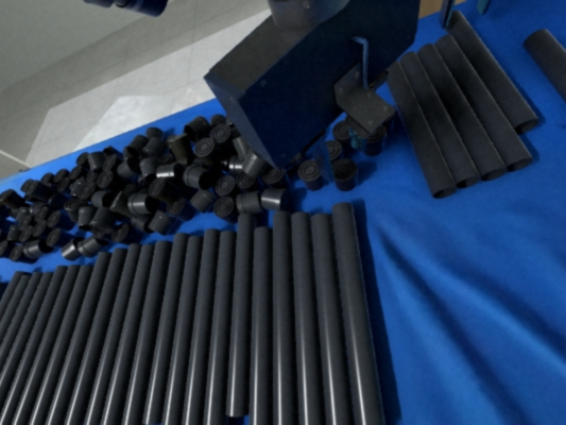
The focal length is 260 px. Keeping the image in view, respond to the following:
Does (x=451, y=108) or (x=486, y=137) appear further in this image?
(x=451, y=108)

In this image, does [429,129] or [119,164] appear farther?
[119,164]

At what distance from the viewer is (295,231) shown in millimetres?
314

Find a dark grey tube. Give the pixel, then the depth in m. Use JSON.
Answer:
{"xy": [322, 233], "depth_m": 0.301}

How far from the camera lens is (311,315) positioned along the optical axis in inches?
10.62

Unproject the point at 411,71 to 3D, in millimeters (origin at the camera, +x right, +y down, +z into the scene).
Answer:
(177, -194, 362)

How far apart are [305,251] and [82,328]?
330mm

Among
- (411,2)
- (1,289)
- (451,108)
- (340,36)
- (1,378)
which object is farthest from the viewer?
(1,289)

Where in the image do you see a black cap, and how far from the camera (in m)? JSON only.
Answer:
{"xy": [137, 141], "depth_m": 0.443}

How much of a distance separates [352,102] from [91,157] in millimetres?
477

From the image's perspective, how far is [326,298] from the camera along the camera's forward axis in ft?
0.885

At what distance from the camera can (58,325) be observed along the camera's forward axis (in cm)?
37.6

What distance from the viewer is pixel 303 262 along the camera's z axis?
29.4 centimetres

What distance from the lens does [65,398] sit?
32.1cm

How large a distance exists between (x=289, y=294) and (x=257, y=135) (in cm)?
18.4

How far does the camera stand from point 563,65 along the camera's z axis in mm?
297

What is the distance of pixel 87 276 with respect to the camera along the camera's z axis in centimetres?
39.8

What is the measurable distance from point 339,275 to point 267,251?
9.0 centimetres

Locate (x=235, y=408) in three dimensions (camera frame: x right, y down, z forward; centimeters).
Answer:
(-4.7, 19.2, 25.3)
